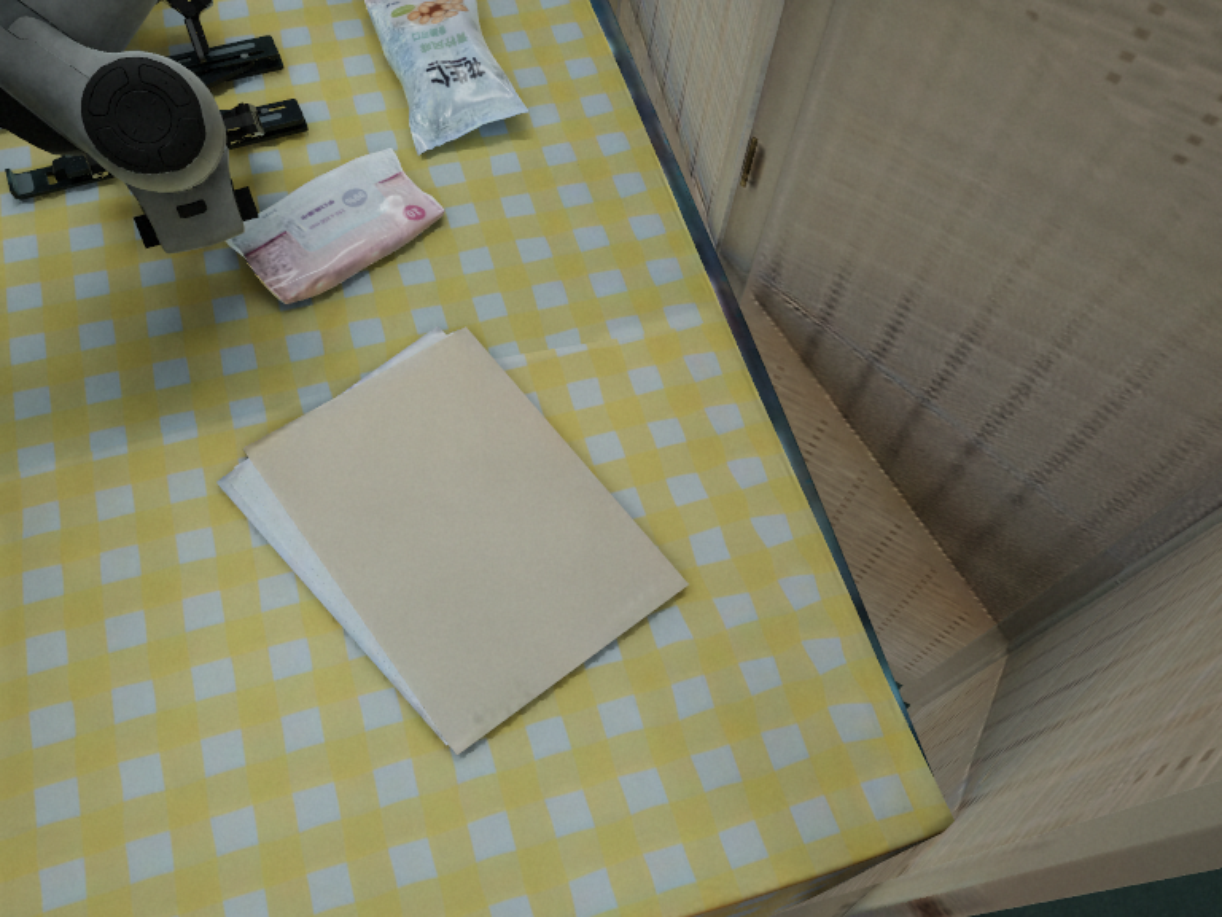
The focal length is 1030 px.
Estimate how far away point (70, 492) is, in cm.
80.4
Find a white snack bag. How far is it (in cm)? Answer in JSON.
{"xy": [419, 51], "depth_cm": 100.1}
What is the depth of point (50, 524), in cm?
79.0
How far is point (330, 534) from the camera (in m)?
0.796
